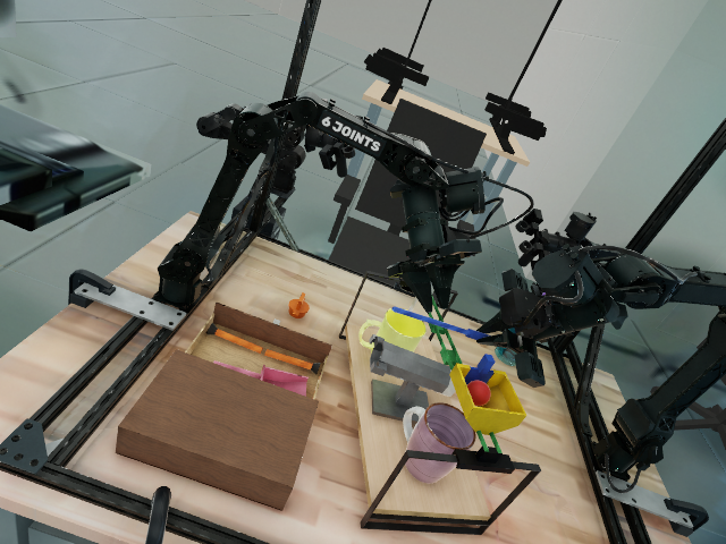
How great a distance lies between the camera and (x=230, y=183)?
2.432 feet

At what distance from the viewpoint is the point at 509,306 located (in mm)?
664

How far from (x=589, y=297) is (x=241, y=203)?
3.242ft

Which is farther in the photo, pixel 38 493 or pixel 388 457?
pixel 388 457

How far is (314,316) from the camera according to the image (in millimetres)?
1021

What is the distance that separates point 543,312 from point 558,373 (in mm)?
571

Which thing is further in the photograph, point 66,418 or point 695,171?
point 695,171

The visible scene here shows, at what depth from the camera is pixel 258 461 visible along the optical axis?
629 millimetres

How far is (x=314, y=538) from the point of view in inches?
24.87

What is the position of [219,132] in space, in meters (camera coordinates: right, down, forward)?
(-0.418, -0.408, 1.338)

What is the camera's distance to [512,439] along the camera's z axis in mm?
922

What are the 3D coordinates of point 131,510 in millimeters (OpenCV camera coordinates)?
(-285, 294, 565)

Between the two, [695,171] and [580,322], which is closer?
[580,322]

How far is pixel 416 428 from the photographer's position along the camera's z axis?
2.289 ft

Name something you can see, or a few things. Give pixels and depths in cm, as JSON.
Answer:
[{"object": "wooden shelf", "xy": [376, 435], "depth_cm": 75.8}, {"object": "yellow container", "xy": [504, 411], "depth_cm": 60.1}, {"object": "gray octagonal cylinder", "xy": [389, 363], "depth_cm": 74.6}, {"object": "rod", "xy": [473, 333], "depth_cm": 76.0}, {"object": "chest", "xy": [209, 417], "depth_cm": 65.8}]

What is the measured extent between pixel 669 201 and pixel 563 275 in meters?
0.587

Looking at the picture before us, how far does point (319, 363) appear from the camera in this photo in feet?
2.837

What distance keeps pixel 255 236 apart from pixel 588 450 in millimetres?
906
